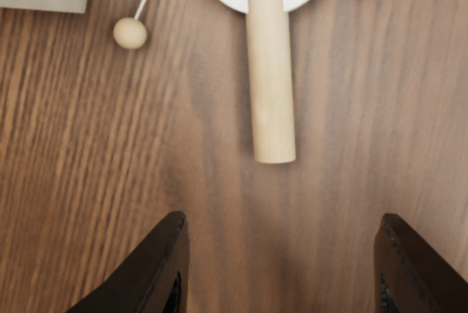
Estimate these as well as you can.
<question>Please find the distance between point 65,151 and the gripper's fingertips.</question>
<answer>125mm</answer>
